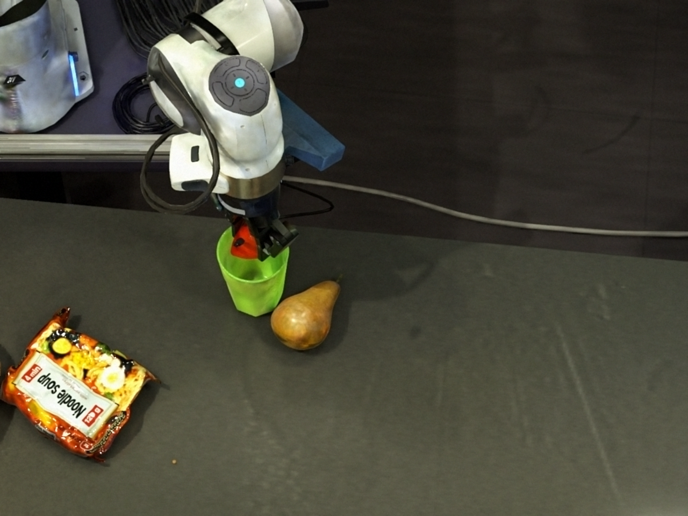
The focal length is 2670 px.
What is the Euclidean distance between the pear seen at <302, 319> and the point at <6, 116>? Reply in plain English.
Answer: Best guess: 0.53 m.
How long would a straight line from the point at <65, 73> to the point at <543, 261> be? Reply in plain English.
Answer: They're about 0.67 m apart.
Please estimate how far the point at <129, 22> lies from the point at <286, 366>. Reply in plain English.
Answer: Somewhere around 0.59 m.
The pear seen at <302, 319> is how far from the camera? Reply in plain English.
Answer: 3.21 m from the camera.
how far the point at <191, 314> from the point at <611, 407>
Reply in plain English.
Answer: Estimated: 0.53 m.
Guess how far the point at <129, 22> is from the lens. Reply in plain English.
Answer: About 3.57 m from the camera.
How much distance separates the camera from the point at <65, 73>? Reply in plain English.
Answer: Estimated at 3.46 m.
